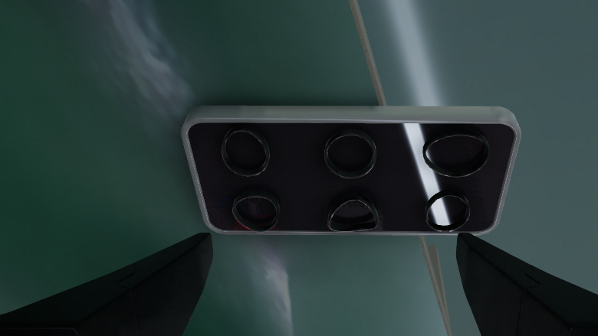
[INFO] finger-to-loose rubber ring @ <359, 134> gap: 6.4 centimeters
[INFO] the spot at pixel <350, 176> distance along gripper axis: 6.9 centimeters
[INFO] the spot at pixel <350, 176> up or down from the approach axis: down
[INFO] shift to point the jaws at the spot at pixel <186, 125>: left by 7.0 centimeters, up by 1.7 centimeters
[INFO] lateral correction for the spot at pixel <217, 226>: left
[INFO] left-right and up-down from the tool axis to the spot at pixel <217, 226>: left by 6.7 centimeters, down by 5.2 centimeters
